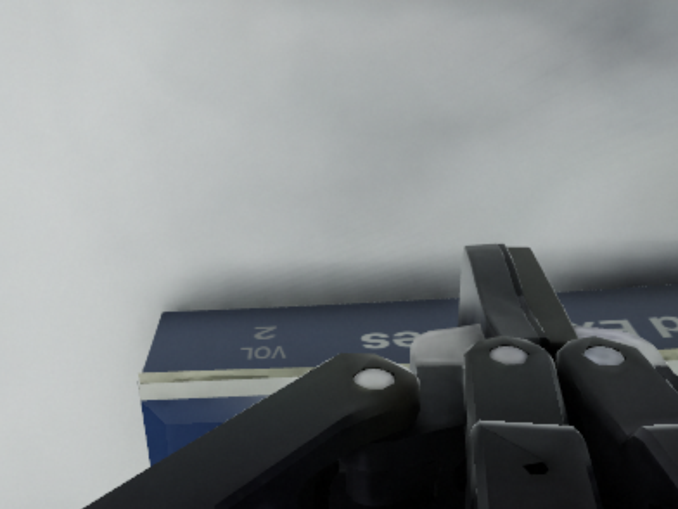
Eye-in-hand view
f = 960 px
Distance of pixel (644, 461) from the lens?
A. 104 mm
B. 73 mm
A
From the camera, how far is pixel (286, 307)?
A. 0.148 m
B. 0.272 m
B
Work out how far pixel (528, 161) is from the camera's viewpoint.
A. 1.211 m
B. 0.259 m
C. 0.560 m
B
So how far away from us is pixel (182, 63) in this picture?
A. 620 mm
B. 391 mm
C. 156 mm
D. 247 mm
D
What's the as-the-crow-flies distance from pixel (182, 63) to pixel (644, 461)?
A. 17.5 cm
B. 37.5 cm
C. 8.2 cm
A
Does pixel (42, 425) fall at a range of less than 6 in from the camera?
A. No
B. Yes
A
